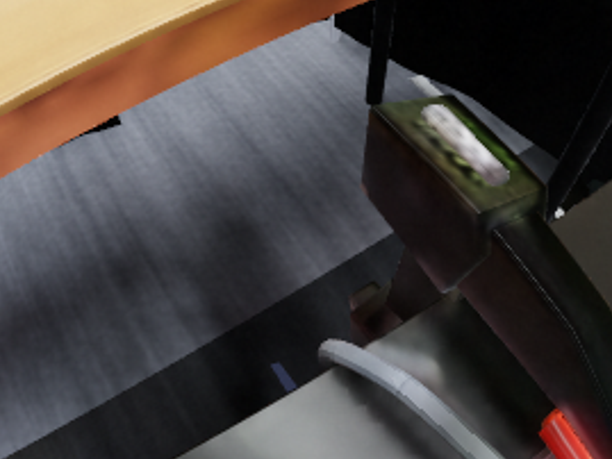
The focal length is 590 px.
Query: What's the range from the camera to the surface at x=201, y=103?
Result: Approx. 129.8 cm
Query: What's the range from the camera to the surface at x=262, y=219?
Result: Approx. 114.1 cm
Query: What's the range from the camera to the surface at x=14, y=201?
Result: Approx. 116.6 cm
